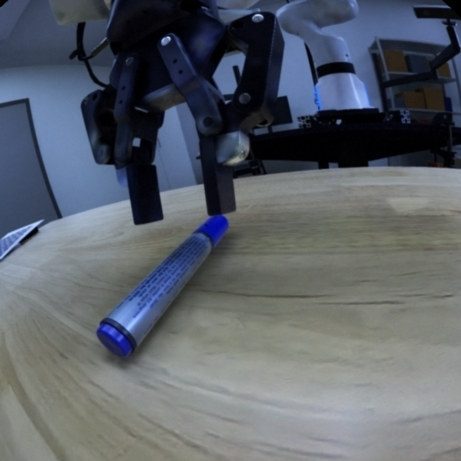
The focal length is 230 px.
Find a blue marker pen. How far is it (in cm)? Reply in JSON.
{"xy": [133, 319], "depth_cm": 8.3}
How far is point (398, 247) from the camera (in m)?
0.107
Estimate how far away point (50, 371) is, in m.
0.078
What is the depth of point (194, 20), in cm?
7.8
